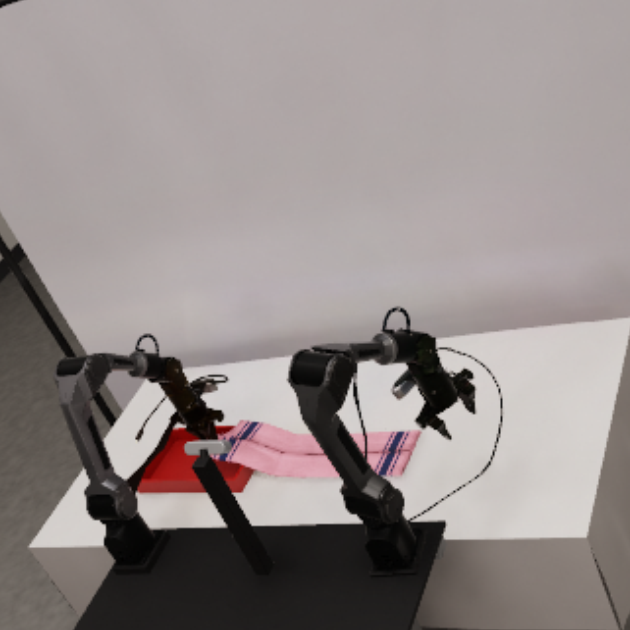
Relative to the camera, the point at [379, 542] sits at a depth of six feet.
The real-world distance between the point at [379, 542] and the point at [83, 621] is approximately two feet.
Of the point at [446, 405] and the point at [52, 566], the one sitting further away is the point at [52, 566].
